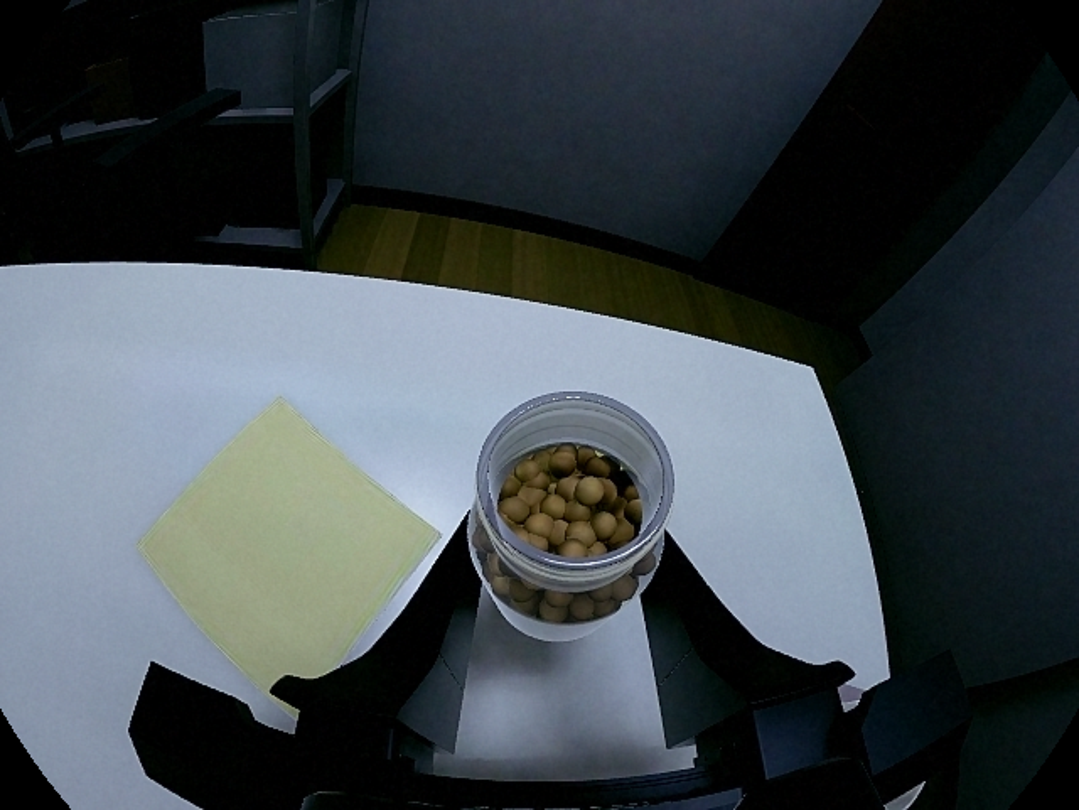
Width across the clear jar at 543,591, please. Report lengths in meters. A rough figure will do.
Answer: 0.03 meters.
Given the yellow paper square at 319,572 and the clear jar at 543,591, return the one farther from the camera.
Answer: The yellow paper square.
